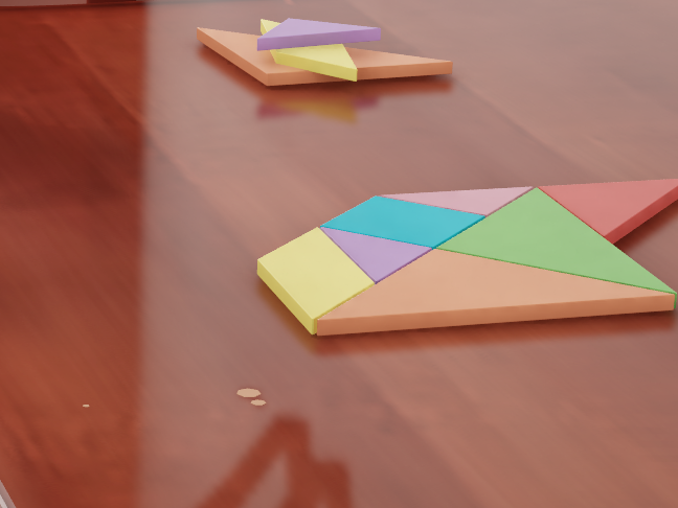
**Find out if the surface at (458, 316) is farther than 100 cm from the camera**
No.

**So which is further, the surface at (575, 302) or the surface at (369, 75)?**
The surface at (369, 75).

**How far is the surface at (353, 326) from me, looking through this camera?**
73.1 cm.

